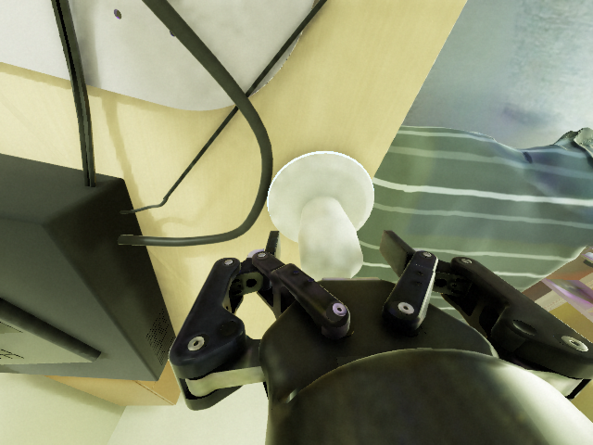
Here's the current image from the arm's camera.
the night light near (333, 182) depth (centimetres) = 18.7
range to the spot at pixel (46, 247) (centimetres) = 16.6
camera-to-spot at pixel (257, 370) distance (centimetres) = 6.3
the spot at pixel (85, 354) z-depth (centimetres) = 29.1
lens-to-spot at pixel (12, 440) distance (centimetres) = 92.7
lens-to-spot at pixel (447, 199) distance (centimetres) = 90.1
